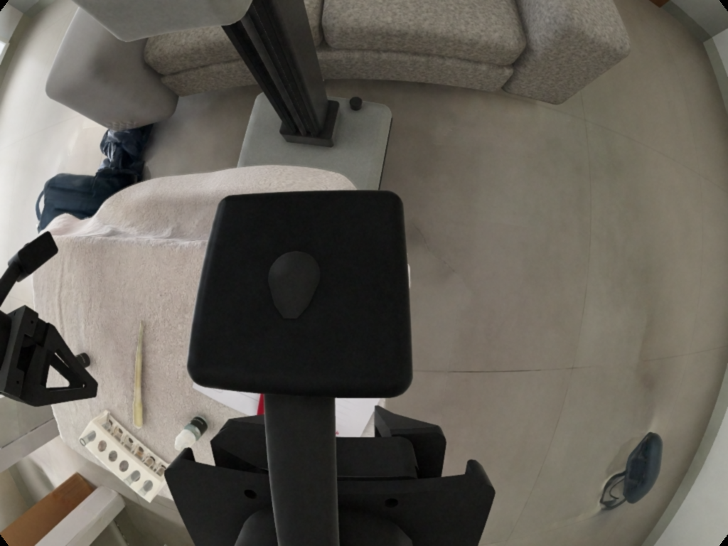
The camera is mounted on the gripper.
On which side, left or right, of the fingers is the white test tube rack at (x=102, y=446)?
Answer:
left
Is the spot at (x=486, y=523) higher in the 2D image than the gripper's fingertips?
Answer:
no
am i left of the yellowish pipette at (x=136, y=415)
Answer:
no
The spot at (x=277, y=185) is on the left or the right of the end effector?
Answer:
left
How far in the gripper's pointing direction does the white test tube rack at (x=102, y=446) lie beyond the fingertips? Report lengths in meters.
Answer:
0.093 meters
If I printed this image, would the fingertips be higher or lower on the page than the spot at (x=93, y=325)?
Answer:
lower
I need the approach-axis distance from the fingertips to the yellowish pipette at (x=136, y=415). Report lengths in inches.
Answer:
4.6 inches
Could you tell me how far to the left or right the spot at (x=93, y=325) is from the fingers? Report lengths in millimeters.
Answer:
357 millimeters to the left
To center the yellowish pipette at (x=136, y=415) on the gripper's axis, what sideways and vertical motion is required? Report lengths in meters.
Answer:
0.285 meters to the left; 0.109 meters down
